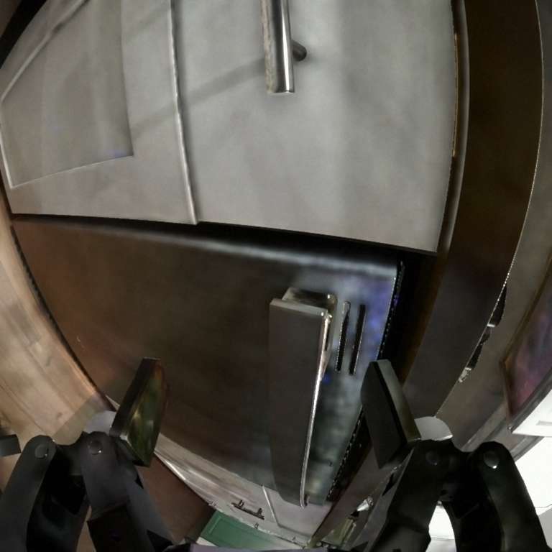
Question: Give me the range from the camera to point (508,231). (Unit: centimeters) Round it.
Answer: approx. 11 centimetres

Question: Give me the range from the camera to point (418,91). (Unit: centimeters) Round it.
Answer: approx. 10 centimetres

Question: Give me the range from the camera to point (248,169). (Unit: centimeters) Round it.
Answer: approx. 16 centimetres

